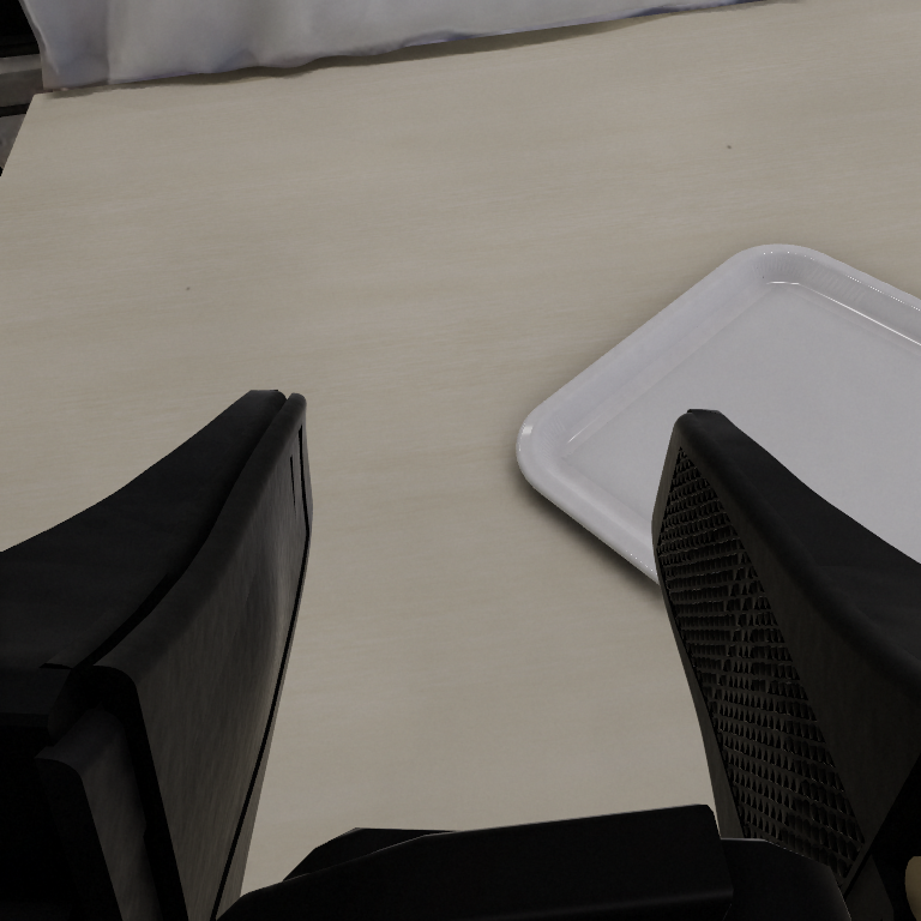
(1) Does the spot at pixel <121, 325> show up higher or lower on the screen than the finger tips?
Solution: Higher
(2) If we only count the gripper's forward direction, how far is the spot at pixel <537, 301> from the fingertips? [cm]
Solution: 30.0 centimetres
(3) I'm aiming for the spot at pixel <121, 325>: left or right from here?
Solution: Left
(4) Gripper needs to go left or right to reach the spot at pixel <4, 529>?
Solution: Left
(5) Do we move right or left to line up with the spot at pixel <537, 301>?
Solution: Right
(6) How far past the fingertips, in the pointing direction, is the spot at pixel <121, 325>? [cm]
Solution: 30.4 centimetres
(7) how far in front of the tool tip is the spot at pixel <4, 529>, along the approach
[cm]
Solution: 18.6 centimetres
